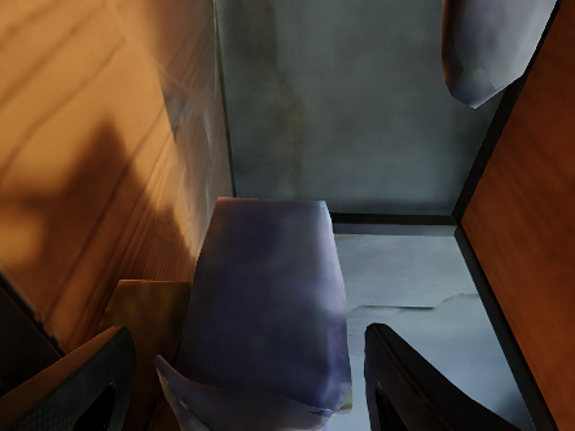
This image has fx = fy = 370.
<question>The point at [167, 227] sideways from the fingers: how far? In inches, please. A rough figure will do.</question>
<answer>left 2in</answer>
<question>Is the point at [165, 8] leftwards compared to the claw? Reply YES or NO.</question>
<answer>YES</answer>
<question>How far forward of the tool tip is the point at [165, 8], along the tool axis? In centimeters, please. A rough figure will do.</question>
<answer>approximately 16cm</answer>
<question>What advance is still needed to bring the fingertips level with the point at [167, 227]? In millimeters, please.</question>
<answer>approximately 111mm</answer>
